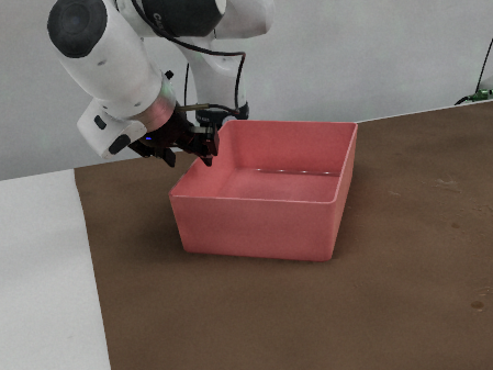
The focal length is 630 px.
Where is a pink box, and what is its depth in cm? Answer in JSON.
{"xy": [301, 212], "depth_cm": 86.1}
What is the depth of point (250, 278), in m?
0.879
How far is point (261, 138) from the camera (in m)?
1.155
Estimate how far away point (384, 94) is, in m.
2.028
